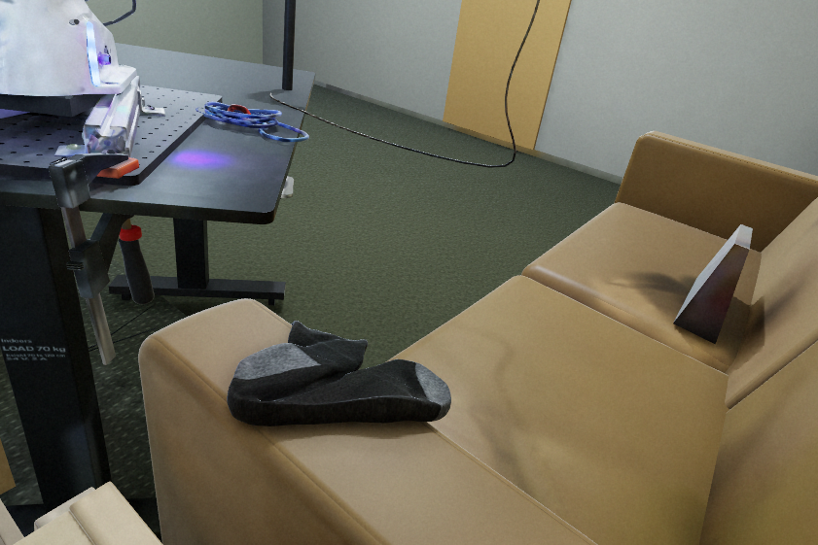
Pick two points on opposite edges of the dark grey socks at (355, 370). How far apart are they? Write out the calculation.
Real span ≈ 15.1 cm
Edges: (234, 374), (428, 369)
Apparent span = sqrt((428 - 234)^2 + (374 - 369)^2) = 194 px
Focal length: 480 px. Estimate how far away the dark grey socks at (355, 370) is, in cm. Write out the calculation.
Depth = focal length * real span / apparent span = 480 * 15.1 / 194 = 37.4 cm
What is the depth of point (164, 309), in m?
1.477
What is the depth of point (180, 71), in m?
1.139
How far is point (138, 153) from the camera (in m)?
0.612
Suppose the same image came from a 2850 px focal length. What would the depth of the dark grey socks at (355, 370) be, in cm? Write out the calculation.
Depth = focal length * real span / apparent span = 2850 * 15.1 / 194 = 221.8 cm
